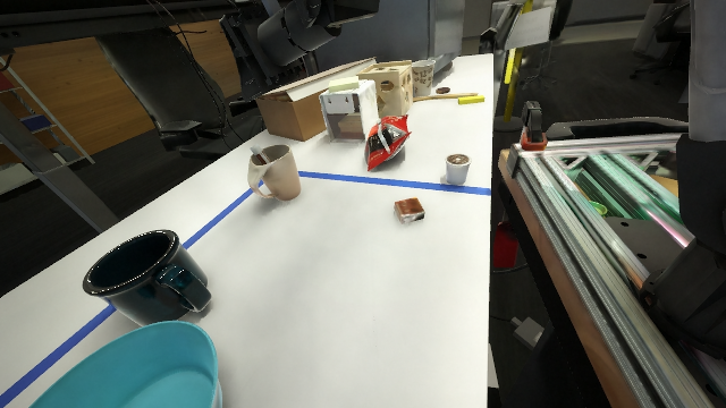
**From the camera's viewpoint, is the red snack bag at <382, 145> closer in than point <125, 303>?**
No

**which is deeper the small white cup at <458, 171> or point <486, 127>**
I think point <486, 127>.

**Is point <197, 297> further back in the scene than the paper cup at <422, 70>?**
No

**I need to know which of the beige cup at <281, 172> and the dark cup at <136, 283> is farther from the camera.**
Looks like the beige cup.

